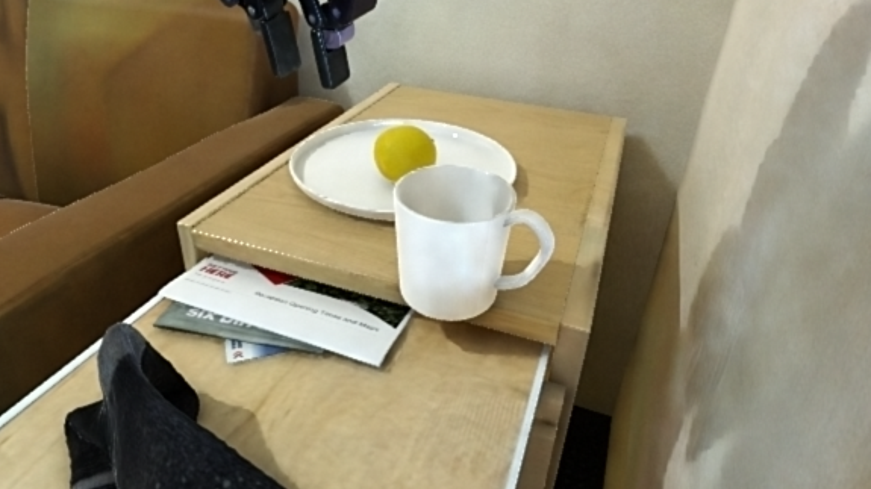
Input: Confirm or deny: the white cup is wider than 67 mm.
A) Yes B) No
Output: A) Yes
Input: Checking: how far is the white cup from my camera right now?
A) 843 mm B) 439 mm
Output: B) 439 mm
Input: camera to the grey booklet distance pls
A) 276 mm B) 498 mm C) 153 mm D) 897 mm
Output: B) 498 mm
